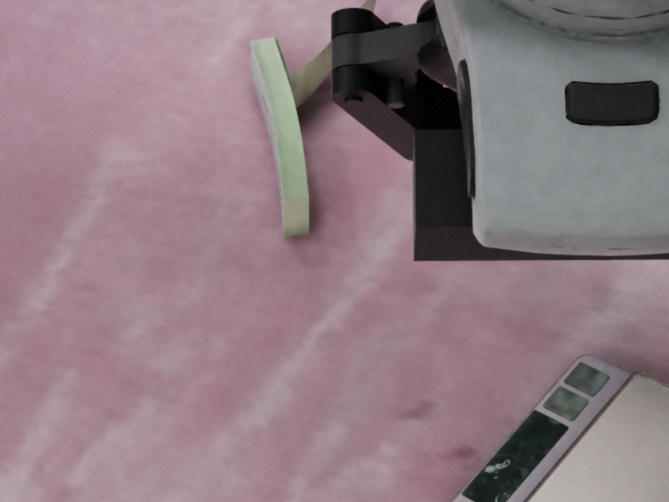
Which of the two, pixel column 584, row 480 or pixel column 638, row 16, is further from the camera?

Pixel column 584, row 480

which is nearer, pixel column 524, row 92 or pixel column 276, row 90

Pixel column 524, row 92

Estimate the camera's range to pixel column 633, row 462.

Roughly 92.6 cm

